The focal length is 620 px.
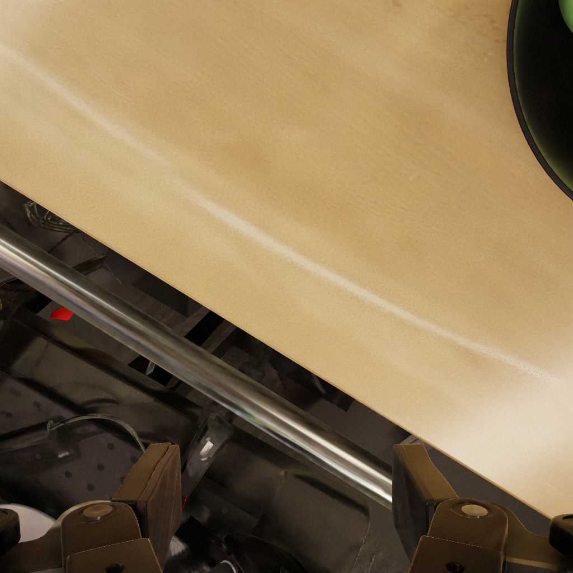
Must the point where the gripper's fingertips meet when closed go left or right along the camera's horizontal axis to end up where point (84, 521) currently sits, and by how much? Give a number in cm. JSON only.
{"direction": "left", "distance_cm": 3.8}

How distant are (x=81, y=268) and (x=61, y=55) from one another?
14.91 inches

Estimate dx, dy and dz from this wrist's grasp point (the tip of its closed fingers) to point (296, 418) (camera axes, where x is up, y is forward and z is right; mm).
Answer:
(-37, 234, 6)

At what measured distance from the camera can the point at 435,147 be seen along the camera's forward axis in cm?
31.7

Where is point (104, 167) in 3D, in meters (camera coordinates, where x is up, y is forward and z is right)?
(0.069, 0.355, -0.105)

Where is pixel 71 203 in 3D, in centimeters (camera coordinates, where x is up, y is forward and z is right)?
(4.9, 36.4, -12.7)

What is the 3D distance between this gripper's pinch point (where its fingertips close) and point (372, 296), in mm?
190

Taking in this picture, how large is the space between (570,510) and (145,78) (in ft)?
1.12

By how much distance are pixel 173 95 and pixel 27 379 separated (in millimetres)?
353

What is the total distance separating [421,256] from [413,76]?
0.09m

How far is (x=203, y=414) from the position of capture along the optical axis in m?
0.54

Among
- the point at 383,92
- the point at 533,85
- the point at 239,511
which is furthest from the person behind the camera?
the point at 239,511

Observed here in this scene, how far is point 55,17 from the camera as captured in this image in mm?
338

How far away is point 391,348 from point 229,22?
19.6cm

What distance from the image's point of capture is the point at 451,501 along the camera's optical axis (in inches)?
4.72

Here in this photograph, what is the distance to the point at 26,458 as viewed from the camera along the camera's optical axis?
0.58m

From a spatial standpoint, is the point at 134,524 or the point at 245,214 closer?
the point at 134,524

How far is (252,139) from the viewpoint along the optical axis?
33.4 cm

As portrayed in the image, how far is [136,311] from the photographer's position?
0.41 meters

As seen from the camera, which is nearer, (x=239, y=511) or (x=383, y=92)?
(x=383, y=92)

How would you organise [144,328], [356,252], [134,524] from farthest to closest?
[144,328], [356,252], [134,524]

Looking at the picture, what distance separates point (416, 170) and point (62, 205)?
206mm

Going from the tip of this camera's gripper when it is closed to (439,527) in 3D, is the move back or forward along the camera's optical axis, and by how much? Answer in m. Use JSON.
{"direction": "back", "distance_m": 0.056}

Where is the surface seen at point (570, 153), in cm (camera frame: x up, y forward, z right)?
(6.2, 28.8, 13.3)

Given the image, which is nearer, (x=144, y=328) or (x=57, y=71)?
(x=57, y=71)

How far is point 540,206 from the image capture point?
31.5cm

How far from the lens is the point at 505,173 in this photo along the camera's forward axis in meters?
0.31
